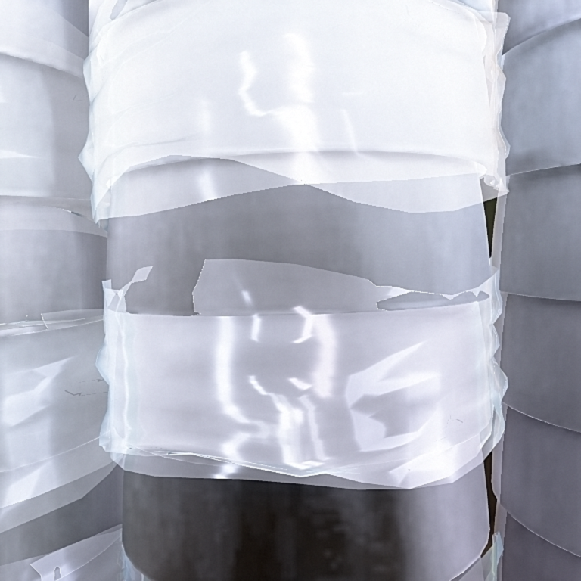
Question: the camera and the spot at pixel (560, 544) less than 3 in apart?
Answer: no

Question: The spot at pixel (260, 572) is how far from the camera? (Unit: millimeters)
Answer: 138 mm

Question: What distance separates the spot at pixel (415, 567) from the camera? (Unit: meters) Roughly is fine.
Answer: 0.14 m

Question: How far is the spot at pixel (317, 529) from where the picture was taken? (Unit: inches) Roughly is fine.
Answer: 5 in

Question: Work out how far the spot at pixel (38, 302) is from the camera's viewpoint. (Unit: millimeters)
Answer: 158 mm

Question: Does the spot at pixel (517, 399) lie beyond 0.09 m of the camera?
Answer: yes

